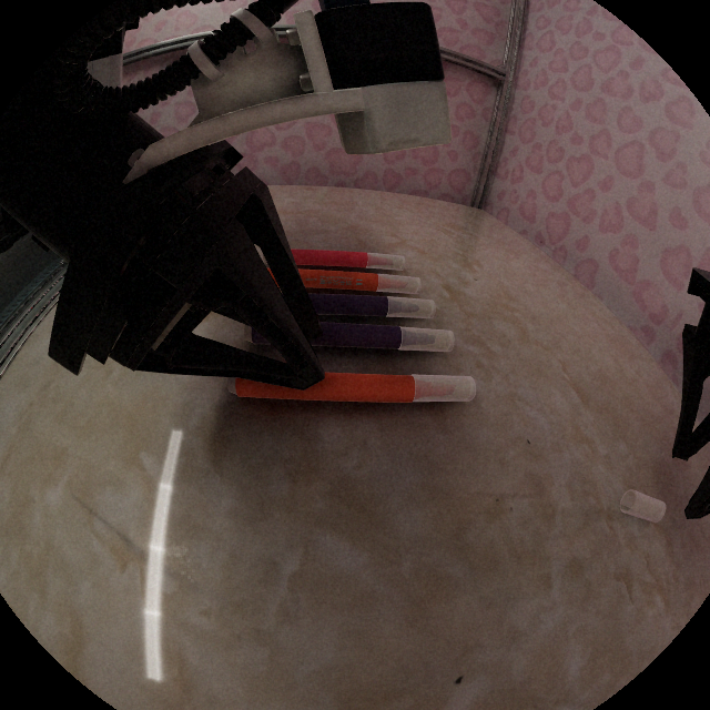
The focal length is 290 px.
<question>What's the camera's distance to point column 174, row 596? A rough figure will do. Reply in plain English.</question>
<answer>Close to 3 inches.</answer>
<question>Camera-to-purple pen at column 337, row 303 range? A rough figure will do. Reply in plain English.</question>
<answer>Roughly 8 inches.</answer>
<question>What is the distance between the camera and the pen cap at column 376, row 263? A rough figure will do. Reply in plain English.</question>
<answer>Estimated at 11 inches.</answer>
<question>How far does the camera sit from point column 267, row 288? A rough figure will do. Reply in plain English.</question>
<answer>It's roughly 3 inches from the lens.</answer>
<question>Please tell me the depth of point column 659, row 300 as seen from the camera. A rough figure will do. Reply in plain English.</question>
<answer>About 10 inches from the camera.</answer>
